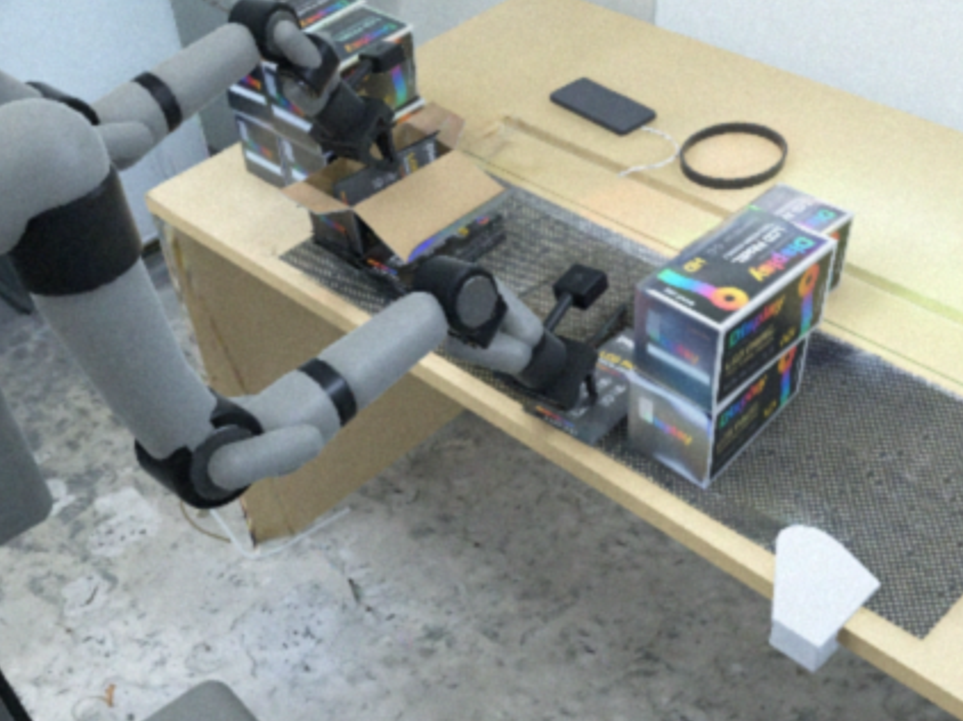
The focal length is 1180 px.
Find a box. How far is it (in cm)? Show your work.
Pixel: (708, 331)
Edge pixels: (641, 375), (816, 232)
Apparent size = √((816 − 641)² + (375 − 232)²) = 226 px
Real size ≈ 21.6 cm
Depth = focal length × real size ÷ apparent size = 1180 × 21.6 ÷ 226 = 112.8 cm
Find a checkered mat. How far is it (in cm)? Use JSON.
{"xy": [879, 464], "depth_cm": 120.5}
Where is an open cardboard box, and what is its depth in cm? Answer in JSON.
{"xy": [434, 208], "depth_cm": 143.8}
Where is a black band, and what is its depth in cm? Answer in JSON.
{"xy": [733, 183], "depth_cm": 155.4}
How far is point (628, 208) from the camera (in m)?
1.559
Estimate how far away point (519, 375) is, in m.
1.163
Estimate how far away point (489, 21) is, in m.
1.946
